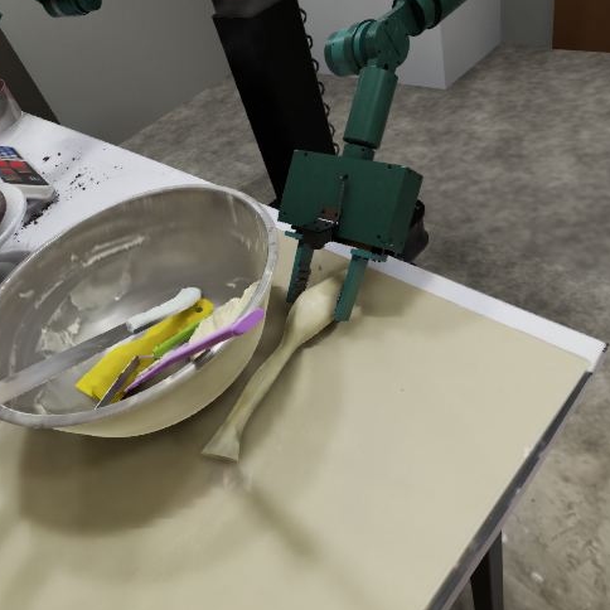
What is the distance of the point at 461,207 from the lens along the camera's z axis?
199.6cm

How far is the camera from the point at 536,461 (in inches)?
17.84

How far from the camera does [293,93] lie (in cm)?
115.2

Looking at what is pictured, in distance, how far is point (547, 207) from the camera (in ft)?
6.147

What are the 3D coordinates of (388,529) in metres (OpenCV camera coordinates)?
(0.070, 0.186, 0.446)

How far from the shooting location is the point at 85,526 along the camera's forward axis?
1.716 feet

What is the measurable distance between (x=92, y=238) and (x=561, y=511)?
1113 mm

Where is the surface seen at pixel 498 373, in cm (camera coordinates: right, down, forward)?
(18.9, 6.6, 51.8)

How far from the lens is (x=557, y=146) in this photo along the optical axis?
2.097 m

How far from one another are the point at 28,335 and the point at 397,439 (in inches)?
17.52

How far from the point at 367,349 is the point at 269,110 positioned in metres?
0.775

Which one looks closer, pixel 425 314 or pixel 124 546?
pixel 124 546

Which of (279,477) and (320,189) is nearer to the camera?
(279,477)

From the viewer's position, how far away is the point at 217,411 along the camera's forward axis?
576 mm

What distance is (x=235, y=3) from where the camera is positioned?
3.341ft

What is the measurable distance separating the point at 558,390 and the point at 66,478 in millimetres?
505

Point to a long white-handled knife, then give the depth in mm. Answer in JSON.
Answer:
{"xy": [139, 325], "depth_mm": 608}

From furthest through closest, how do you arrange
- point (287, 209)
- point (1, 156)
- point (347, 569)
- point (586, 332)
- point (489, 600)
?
point (586, 332) > point (1, 156) > point (489, 600) > point (287, 209) > point (347, 569)

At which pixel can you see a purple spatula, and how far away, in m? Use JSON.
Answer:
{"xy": [236, 327], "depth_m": 0.342}
